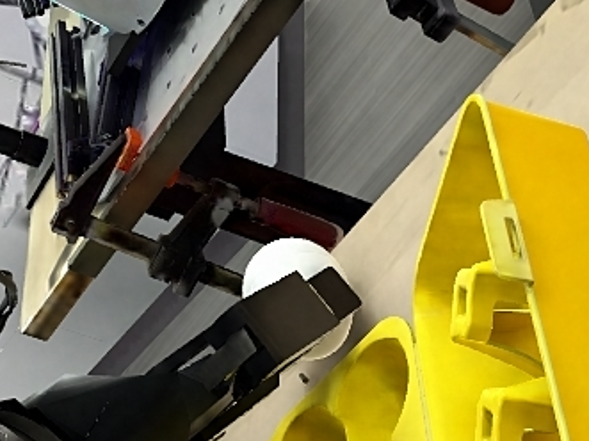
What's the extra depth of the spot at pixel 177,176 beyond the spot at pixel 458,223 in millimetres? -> About 556 millimeters
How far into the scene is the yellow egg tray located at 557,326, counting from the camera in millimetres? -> About 344 millimeters
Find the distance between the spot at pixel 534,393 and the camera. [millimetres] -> About 366 millimeters
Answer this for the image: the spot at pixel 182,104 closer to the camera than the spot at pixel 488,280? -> No
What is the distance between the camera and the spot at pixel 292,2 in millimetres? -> About 889 millimeters
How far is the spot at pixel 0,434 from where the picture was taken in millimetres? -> About 412 millimeters
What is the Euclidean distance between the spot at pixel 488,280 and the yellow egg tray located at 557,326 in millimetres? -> About 57 millimeters
